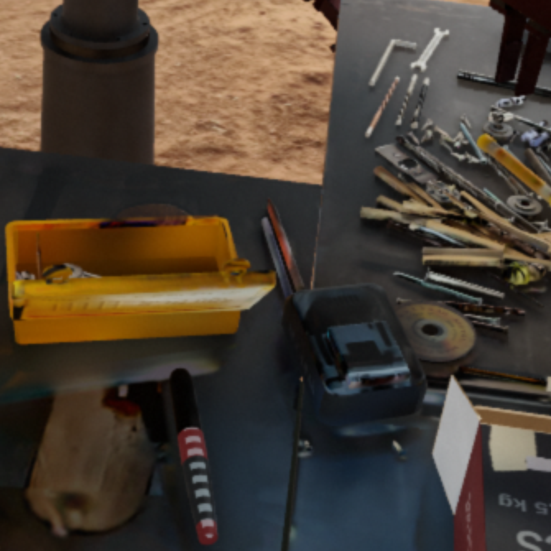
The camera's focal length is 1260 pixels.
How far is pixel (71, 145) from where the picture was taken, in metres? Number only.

1.743

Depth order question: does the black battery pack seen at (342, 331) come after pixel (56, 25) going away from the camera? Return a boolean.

false

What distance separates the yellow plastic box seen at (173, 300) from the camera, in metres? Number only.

0.879

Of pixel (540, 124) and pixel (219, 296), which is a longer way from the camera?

pixel (540, 124)

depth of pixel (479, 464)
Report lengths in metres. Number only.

0.772

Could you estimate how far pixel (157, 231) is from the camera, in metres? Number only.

1.022

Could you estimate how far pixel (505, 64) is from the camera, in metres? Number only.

1.252

